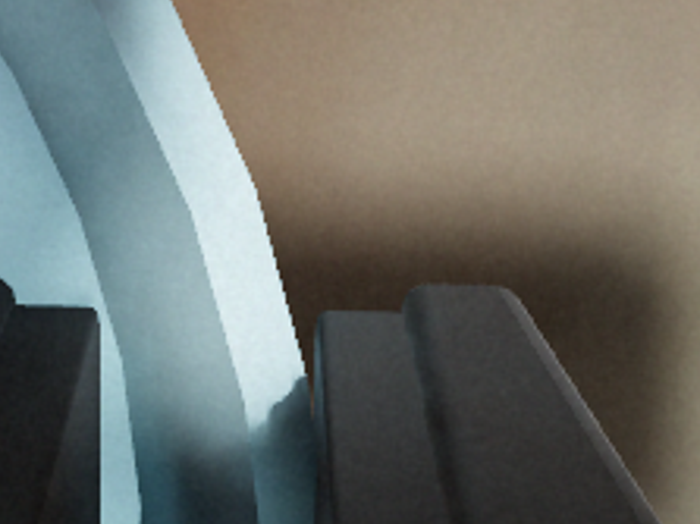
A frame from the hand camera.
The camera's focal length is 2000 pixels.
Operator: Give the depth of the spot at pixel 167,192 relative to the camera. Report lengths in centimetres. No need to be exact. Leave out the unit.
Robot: 6
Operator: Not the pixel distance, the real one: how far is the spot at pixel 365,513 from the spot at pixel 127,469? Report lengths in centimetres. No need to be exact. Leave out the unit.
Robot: 2
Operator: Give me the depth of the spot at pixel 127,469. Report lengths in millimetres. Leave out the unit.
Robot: 74
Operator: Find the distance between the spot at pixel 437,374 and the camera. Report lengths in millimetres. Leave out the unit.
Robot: 62
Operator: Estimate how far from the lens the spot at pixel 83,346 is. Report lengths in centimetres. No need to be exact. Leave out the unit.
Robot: 7
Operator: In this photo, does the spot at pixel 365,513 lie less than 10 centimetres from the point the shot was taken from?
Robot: Yes
